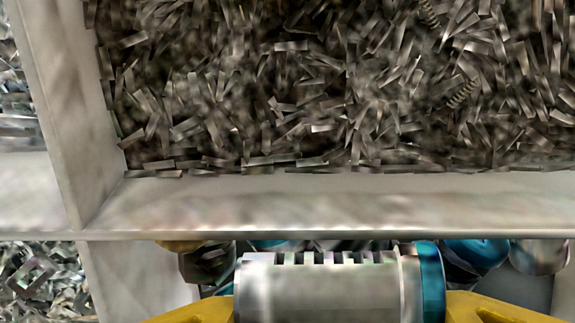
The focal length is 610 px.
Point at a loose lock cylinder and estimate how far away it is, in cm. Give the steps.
Pixel: (315, 299)
Opposite edges: (234, 285), (446, 294)
Apparent span = sqrt((446 - 234)^2 + (294 - 285)^2) = 212 px
Actual span: about 2.9 cm
Distance from the camera = focal length * actual span / apparent span = 610 * 2.9 / 212 = 8.3 cm
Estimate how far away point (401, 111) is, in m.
0.10
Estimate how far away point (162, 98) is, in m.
0.10
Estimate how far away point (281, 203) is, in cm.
9.8
